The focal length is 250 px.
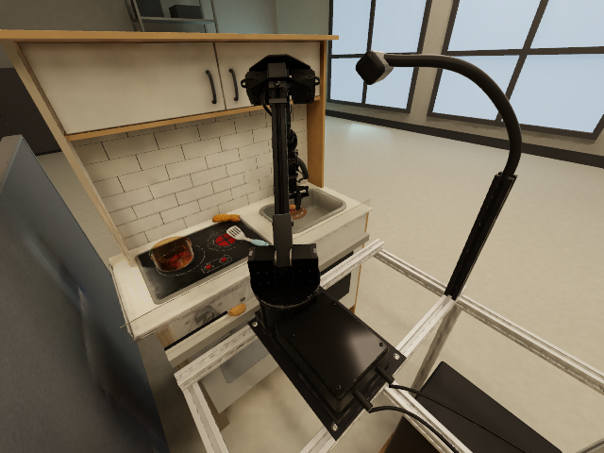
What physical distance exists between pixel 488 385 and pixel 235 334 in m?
0.918

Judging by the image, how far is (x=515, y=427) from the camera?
1.509 ft

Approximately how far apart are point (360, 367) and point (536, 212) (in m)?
2.075

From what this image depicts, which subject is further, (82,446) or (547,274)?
(547,274)

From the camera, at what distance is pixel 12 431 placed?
24.3 centimetres

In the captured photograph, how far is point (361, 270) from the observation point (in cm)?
129.0

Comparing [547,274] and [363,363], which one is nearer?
[363,363]

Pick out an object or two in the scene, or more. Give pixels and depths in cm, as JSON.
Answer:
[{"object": "amber pot", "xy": [171, 248], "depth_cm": 61.1}, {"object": "cupboard door", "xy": [151, 93], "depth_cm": 47.9}]

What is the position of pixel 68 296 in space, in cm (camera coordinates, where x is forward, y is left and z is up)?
(54.0, 50.3, -15.1)

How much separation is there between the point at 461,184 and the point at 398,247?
1103 mm

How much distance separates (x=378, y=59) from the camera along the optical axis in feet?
0.844

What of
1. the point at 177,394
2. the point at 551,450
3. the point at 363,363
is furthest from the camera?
the point at 177,394

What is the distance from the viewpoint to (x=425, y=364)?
0.602m

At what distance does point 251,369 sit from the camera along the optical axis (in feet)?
2.326

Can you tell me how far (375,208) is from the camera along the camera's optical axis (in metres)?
1.799

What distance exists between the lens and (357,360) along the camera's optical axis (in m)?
0.290

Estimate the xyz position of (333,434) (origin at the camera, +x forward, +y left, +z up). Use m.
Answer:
(0.287, -0.036, -0.238)

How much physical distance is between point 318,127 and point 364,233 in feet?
1.269
